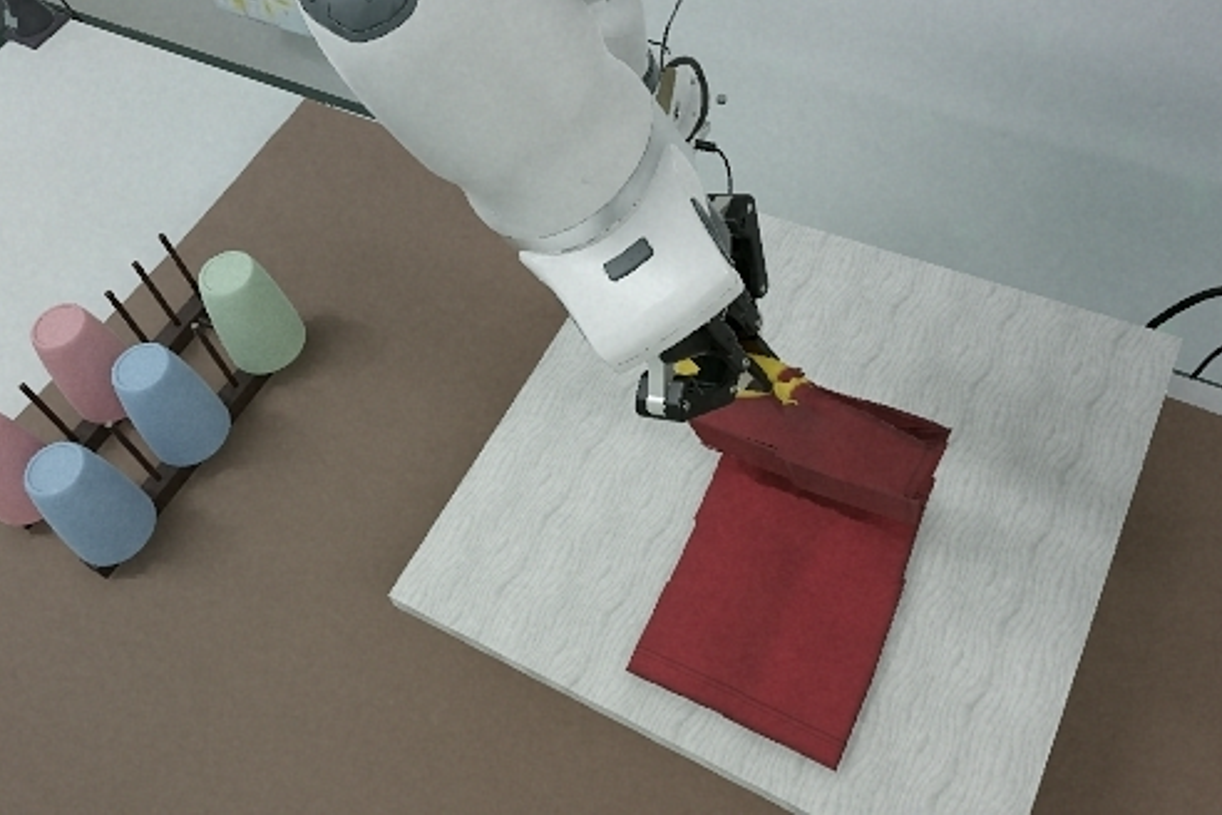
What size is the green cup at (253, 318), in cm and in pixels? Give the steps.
Physical size ≈ 12.5 cm
Opposite edges: (216, 256), (283, 367)
Size in the image = √((283 − 216)² + (367 − 256)²) = 130 px
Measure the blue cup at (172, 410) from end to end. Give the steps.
Physical size ≈ 12.2 cm
Opposite edges: (119, 357), (213, 451)
Size in the image = √((213 − 119)² + (451 − 357)²) = 133 px
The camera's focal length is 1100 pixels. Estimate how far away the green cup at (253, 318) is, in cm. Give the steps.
Distance from the camera = focal length × physical size ÷ size in the image = 1100 × 12.5 ÷ 130 = 105.8 cm
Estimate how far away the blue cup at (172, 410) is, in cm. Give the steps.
Distance from the camera = focal length × physical size ÷ size in the image = 1100 × 12.2 ÷ 133 = 100.9 cm
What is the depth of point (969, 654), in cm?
73.6
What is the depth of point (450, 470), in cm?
100.4
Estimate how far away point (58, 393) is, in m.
1.130
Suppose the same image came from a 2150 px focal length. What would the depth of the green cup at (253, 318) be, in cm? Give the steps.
Distance from the camera = focal length × physical size ÷ size in the image = 2150 × 12.5 ÷ 130 = 206.7 cm
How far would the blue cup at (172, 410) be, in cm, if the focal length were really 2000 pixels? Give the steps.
Distance from the camera = focal length × physical size ÷ size in the image = 2000 × 12.2 ÷ 133 = 183.5 cm
